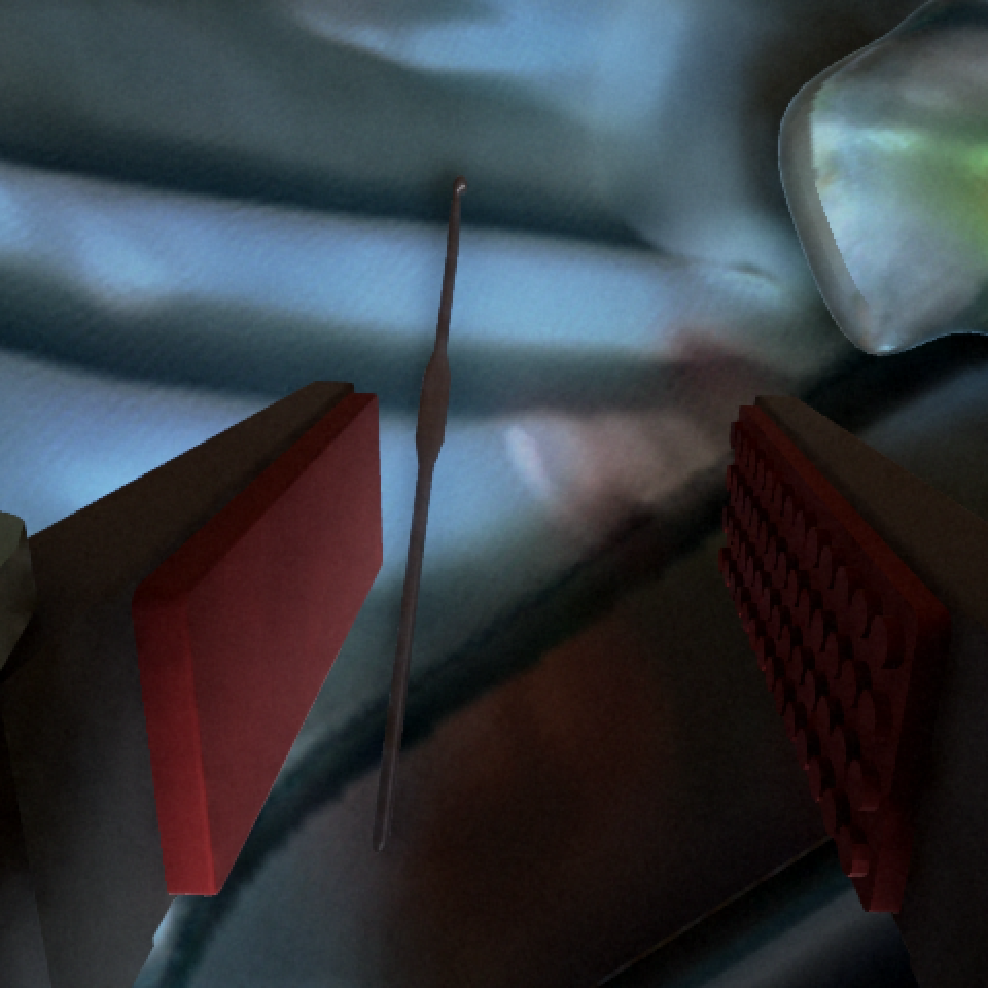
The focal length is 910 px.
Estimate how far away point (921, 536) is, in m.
0.06
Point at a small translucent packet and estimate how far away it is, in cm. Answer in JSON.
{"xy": [976, 173], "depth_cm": 17.6}
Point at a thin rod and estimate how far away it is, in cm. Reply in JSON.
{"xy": [427, 431], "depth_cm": 17.8}
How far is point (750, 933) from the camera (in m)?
0.11
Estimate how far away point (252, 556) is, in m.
0.06
